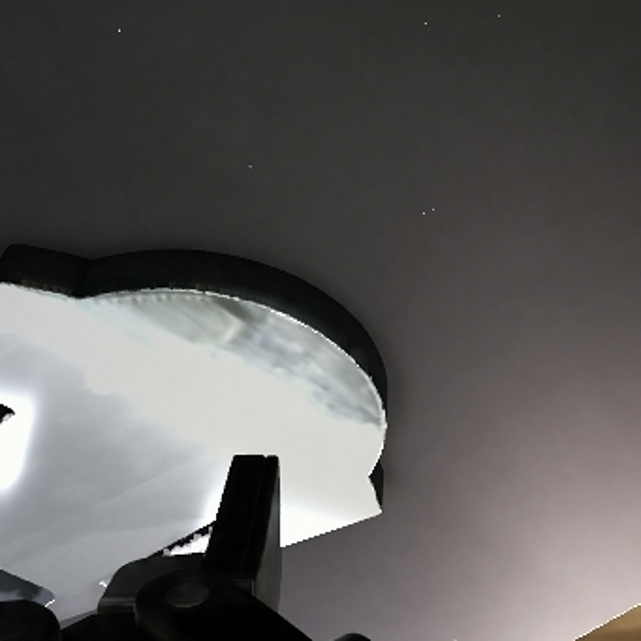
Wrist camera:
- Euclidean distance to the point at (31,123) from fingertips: 20.4 centimetres
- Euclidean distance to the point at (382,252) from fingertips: 17.4 centimetres
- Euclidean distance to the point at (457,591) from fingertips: 35.9 centimetres
